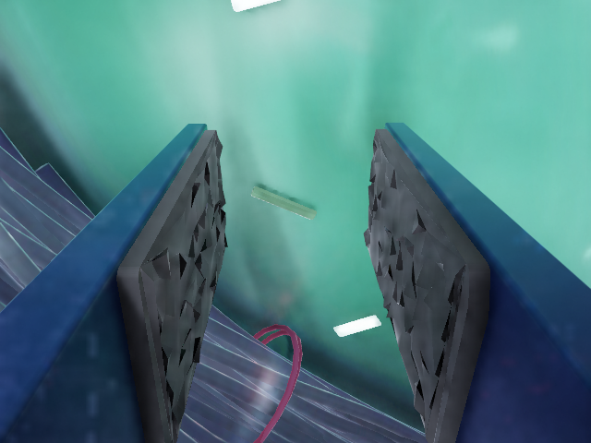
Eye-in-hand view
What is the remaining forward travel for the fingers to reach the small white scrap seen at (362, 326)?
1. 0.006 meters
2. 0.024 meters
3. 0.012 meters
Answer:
2. 0.024 meters
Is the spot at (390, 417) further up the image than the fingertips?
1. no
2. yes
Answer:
1. no
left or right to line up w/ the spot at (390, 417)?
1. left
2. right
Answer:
2. right
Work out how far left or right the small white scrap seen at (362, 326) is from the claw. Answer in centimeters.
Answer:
2.0 centimeters right
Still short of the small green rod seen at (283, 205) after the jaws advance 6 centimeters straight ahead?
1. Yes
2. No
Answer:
2. No
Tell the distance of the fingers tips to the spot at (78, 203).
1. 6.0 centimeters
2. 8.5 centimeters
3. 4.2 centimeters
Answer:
1. 6.0 centimeters
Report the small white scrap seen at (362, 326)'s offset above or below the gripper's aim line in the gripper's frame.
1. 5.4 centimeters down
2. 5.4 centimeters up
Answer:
1. 5.4 centimeters down
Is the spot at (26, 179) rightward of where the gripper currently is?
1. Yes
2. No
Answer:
2. No
